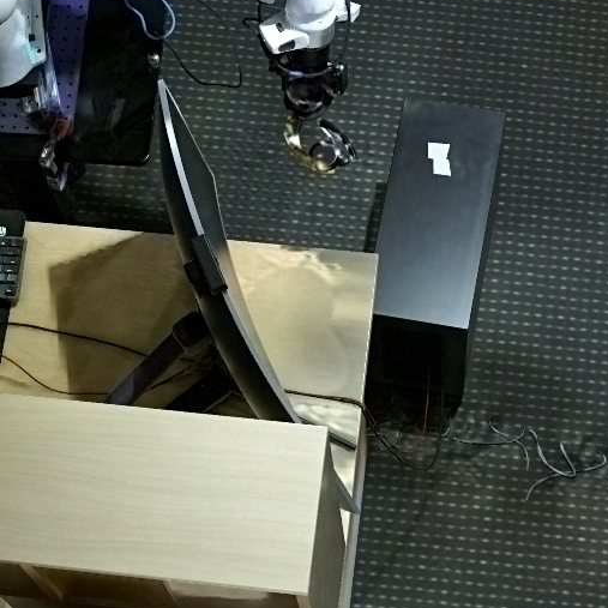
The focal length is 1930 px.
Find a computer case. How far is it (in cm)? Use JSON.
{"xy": [439, 162], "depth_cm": 413.2}
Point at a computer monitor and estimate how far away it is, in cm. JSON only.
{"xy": [192, 335], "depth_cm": 327.9}
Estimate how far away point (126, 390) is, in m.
3.332
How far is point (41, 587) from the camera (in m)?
2.916
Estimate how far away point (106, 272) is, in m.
3.734
